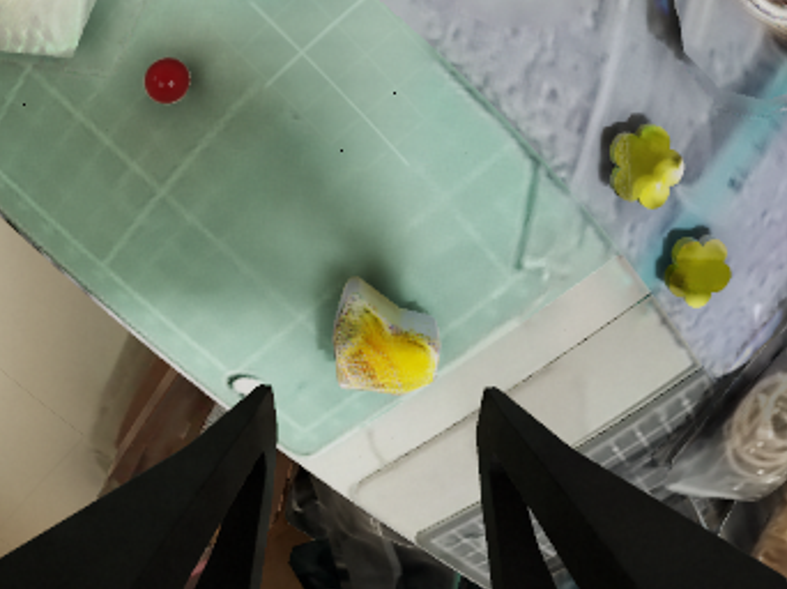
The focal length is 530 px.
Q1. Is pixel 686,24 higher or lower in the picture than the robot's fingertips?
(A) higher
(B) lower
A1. A

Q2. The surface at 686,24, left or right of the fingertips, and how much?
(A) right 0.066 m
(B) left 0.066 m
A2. A

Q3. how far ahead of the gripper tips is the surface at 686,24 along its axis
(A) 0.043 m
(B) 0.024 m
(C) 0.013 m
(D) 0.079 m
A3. B

